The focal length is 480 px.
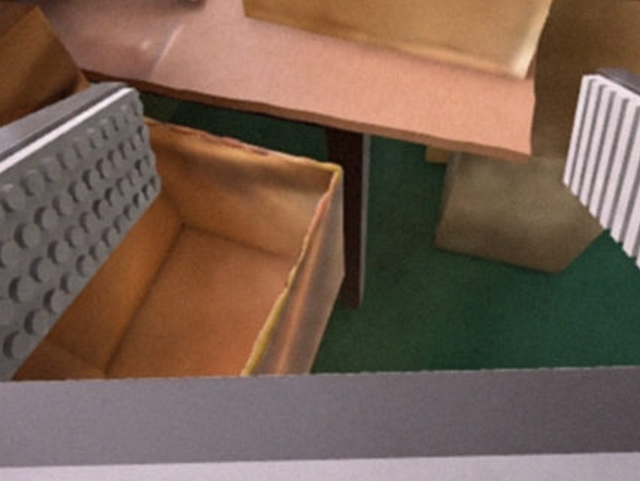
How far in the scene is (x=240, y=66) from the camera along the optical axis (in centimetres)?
49.1

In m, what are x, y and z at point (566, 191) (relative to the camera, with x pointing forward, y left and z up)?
(0.832, -0.449, 0.088)

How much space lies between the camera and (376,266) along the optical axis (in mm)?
1168

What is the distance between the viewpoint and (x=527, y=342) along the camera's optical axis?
1.06m

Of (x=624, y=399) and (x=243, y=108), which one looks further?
(x=243, y=108)

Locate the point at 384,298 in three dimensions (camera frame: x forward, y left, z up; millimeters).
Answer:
(1134, -154, -133)

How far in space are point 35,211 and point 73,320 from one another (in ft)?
1.66

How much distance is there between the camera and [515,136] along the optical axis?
0.43 metres

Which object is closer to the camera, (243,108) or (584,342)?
(243,108)

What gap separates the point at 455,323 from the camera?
109.6 centimetres

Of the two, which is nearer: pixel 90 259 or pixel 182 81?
pixel 90 259

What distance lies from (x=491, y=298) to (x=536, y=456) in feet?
3.83

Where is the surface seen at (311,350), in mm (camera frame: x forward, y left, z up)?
(550, 8, -121)

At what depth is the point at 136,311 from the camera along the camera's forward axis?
0.63m

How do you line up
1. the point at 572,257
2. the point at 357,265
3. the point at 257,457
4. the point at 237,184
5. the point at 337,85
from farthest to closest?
the point at 572,257
the point at 357,265
the point at 237,184
the point at 337,85
the point at 257,457

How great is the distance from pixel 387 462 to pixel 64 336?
558 mm

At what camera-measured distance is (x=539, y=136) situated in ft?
2.40

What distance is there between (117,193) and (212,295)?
21.82 inches

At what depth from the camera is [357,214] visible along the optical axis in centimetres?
70.0

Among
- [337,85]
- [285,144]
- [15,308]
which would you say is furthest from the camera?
[285,144]

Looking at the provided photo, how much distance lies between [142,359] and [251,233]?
0.19 meters

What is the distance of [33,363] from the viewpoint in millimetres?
445

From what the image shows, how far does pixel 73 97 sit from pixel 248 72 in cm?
43.2
